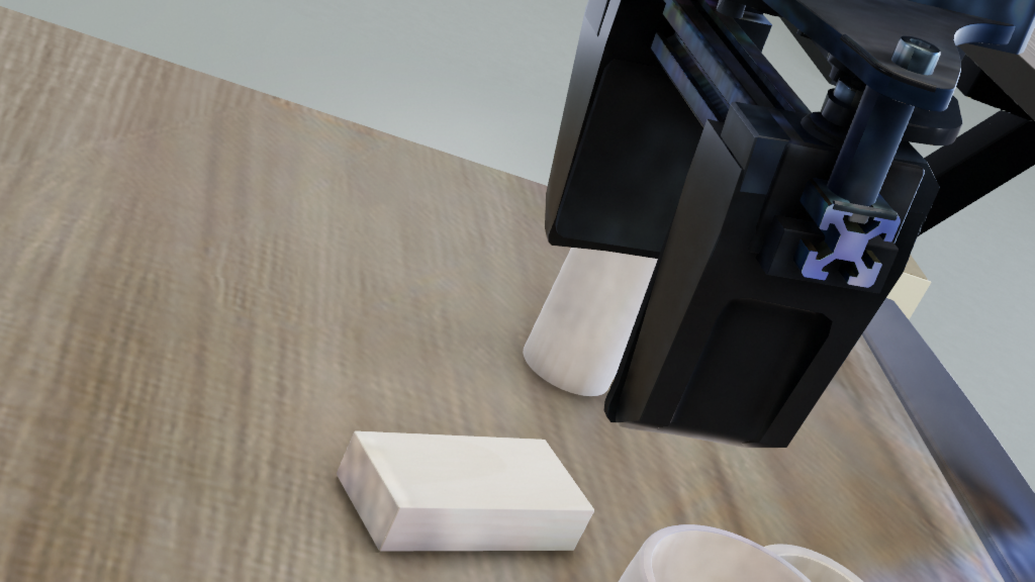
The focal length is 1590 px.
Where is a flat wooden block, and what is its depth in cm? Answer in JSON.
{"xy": [440, 470], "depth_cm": 40.2}
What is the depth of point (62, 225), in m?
0.460
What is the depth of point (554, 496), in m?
0.413
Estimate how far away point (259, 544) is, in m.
0.372
